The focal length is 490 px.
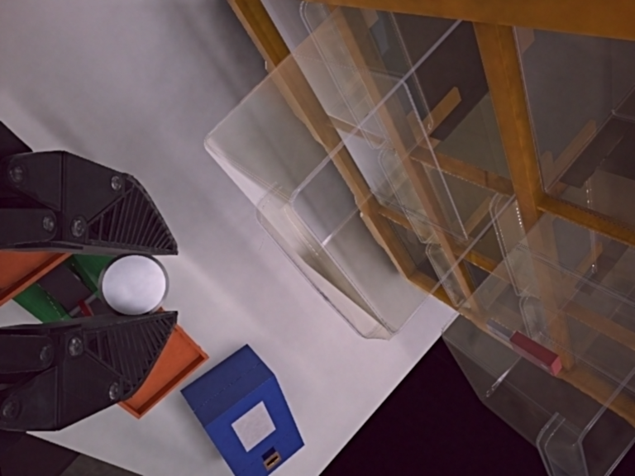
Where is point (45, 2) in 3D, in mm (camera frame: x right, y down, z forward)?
(-153, -132, 275)

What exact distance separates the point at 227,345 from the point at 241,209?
0.466 feet

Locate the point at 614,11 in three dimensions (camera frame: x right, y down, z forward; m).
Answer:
(0.084, -0.064, 0.139)

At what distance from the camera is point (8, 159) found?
109mm

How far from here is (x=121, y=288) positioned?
0.564ft

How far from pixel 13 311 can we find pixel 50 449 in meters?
0.647

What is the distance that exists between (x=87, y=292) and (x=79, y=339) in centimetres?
21.3

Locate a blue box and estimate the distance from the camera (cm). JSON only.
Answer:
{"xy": [260, 415], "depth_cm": 46.2}

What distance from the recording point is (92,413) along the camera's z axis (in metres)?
0.134

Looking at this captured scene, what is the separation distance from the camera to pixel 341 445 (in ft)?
2.252

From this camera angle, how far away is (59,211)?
125 millimetres

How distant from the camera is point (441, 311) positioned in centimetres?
70.1

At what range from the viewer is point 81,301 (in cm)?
32.1

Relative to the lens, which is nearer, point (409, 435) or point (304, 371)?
point (304, 371)

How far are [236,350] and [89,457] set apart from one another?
0.976 m

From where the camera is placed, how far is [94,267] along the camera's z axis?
1.151 ft

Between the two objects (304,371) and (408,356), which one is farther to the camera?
(408,356)
